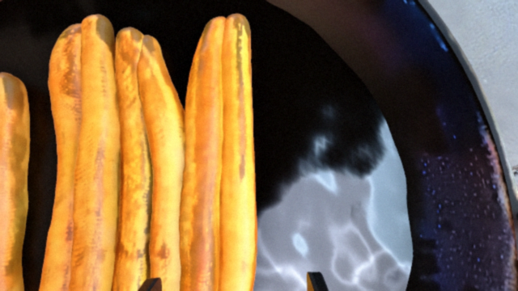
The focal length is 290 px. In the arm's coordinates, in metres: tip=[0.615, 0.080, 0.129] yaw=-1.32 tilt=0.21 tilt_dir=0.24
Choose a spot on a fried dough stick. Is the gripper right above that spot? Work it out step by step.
Fried dough stick: at (211, 165)
Spot straight below the gripper: (243, 253)
Offset right in the image ≈ -0.025 m
Offset up in the image ≈ 0.071 m
Image right, in the arm's axes = (cos(yaw), sin(yaw)) = (cos(-1.32), sin(-1.32)) = (0.248, -0.969)
Image up, in the arm's axes = (-sin(yaw), cos(yaw)) = (0.969, 0.248)
Move = offset right · image right + offset up · image up = -0.025 · (0.248, -0.969) + 0.071 · (0.969, 0.248) = (0.063, 0.042) m
Goal = tip + move = (0.615, 0.080) + (0.063, 0.042) = (0.678, 0.122) m
Length of the move = √(0.063² + 0.042²) = 0.076 m
Lined up (within 0.02 m)? 0.076 ≥ 0.02, so no
